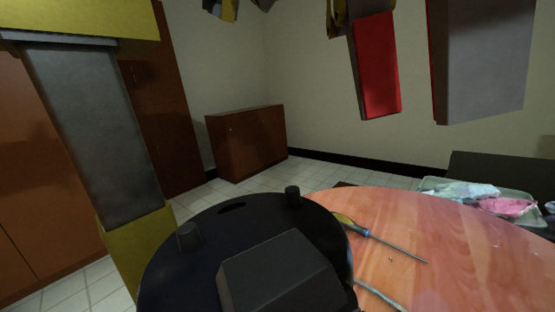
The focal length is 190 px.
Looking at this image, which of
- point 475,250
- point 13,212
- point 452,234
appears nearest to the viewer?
point 475,250

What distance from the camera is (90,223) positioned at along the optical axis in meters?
1.379

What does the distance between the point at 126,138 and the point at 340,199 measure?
55.4 cm

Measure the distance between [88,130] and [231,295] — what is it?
41.2 centimetres

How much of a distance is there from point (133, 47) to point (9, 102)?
131.3 centimetres

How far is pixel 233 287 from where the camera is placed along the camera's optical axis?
0.185 m

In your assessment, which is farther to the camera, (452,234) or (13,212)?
(13,212)

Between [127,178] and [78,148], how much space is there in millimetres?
99

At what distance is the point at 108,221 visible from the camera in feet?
1.344

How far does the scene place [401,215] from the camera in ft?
1.535

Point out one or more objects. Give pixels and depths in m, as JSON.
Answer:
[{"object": "screwdriver", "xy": [350, 226], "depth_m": 0.425}, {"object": "beige-grey cord", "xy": [364, 285], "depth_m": 0.311}, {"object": "crumpled bag", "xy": [459, 194], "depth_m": 0.517}, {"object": "pink cloth", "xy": [489, 204], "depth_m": 0.488}]

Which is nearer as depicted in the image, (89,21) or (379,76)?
(379,76)

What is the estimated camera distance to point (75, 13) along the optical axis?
32.2 cm

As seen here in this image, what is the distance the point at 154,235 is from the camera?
0.471m

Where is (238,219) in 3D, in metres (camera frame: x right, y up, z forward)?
(-0.075, -0.121, 0.362)

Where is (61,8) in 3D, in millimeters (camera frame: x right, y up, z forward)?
(-350, 239, 310)

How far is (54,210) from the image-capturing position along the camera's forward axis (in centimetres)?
124.0

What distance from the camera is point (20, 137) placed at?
3.619 ft
